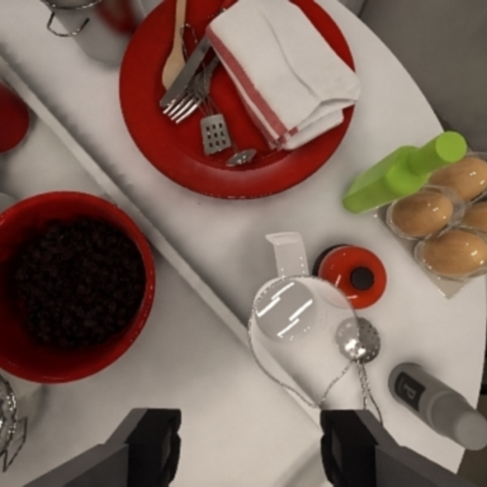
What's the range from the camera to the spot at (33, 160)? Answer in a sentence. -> I'd say 26.6 centimetres.
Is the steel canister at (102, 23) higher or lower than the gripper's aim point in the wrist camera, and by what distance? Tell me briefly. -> Just 29.3 centimetres up.
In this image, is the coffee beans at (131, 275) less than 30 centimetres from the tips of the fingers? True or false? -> true
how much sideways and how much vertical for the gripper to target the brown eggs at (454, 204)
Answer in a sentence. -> Move 17.2 centimetres right and 10.2 centimetres up.
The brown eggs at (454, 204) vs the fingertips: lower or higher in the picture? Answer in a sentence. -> In the picture, the brown eggs at (454, 204) appears higher than the fingertips.
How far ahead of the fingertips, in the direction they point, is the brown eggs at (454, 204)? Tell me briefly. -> Something like 11.2 centimetres.
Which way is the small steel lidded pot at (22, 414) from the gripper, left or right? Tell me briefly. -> Confirmed: left.
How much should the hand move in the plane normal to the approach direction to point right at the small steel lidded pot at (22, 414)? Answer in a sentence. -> Shift 21.0 centimetres left and 8.6 centimetres down.
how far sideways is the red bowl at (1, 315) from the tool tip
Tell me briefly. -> Around 22.4 centimetres left.
